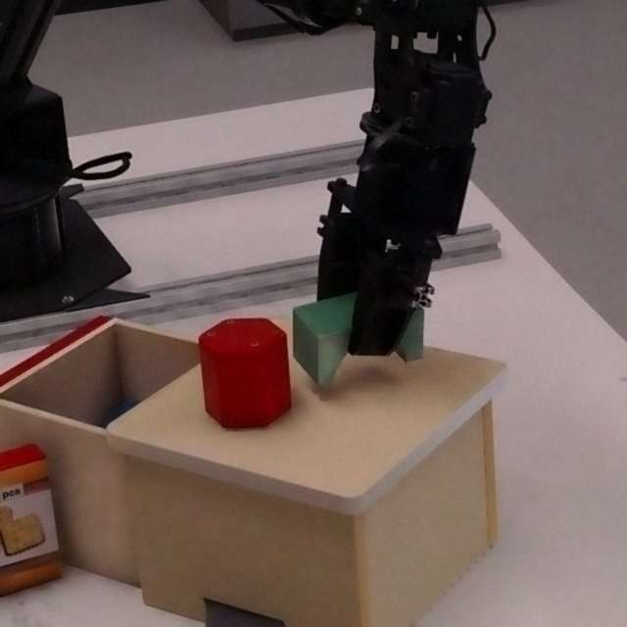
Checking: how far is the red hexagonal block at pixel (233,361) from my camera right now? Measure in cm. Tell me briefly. Estimated at 97.2 cm.
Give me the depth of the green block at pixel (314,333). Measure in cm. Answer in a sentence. It's 98.7 cm away.
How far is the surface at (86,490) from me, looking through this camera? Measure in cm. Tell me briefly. 105.4 cm.
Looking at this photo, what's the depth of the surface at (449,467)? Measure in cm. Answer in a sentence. That's 101.7 cm.
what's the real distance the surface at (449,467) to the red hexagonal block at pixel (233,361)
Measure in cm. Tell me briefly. Best guess: 12.7 cm.
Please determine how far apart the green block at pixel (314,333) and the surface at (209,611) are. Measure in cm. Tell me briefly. About 15.1 cm.
